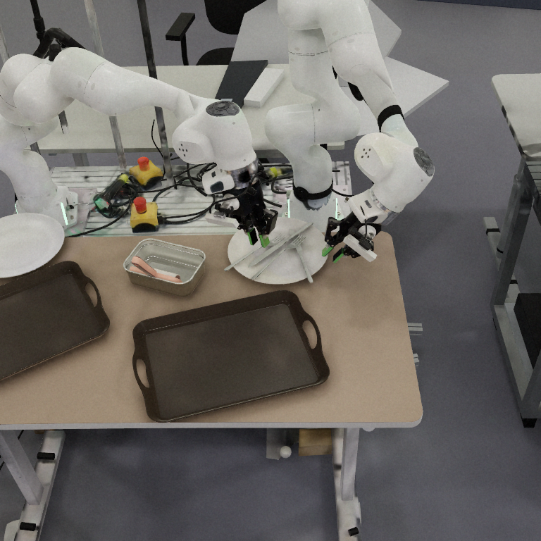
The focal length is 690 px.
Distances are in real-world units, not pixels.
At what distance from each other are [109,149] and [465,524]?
1731mm

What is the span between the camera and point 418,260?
3067 mm

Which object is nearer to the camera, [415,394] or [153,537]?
[415,394]

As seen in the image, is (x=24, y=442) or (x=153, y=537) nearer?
(x=153, y=537)

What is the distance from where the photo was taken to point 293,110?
180.2 cm

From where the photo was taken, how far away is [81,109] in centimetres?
264.6

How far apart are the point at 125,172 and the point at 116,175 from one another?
7.0 centimetres

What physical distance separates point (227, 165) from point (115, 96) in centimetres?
29.1

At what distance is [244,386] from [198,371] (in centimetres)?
11.0

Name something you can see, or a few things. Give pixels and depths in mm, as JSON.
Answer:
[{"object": "silver metal rectangular container", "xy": [168, 255], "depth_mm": 1769}, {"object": "white box", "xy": [263, 92], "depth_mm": 2639}, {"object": "dark brown serving tray", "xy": [179, 368], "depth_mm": 1516}]

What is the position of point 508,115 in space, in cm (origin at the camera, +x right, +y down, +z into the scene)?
(87.8, -57.4, 254.4)

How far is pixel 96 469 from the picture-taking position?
7.724 feet

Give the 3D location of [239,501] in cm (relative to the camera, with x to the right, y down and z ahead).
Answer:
(-10.0, 75.4, 225.2)

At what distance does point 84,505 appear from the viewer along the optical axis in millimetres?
2259

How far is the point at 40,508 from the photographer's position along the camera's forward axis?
2185 mm

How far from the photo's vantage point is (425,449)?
93.26 inches

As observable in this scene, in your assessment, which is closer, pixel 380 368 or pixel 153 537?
pixel 380 368

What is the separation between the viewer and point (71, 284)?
172.2cm
